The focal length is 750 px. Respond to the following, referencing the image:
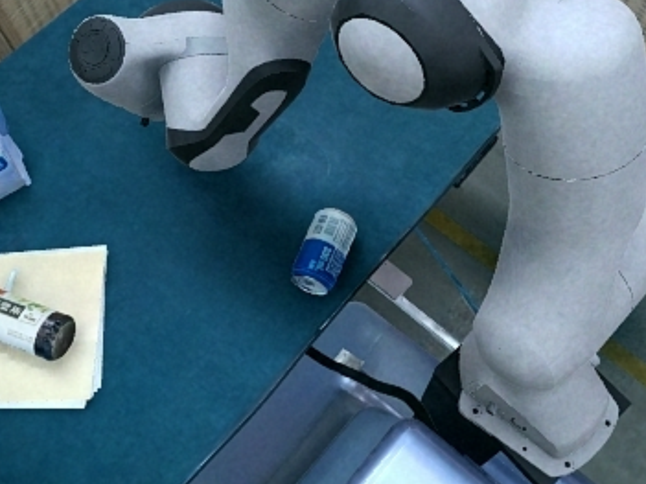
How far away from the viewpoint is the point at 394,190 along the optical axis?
1149 millimetres

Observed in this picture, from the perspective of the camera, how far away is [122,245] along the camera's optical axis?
43.98 inches

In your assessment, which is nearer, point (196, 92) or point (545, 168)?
point (545, 168)

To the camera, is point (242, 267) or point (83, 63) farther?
point (242, 267)

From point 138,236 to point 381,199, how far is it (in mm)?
366

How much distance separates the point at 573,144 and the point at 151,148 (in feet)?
2.65

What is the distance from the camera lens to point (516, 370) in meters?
0.65

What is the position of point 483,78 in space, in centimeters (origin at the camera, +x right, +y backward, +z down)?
(10.4, -48.4, -10.6)

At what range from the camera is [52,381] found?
1.03 m

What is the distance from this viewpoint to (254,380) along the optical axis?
103.0 cm

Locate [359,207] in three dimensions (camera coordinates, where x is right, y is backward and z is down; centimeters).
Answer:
(5.6, -113.8, -5.3)

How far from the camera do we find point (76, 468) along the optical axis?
0.99m

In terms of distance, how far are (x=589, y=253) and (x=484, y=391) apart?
1.279 feet

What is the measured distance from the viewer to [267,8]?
0.60 meters

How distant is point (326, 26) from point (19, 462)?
0.71 m

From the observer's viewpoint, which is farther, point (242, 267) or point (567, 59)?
point (242, 267)

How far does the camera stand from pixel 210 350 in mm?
1049

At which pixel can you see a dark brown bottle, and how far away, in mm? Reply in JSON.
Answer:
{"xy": [23, 315], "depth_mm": 1000}
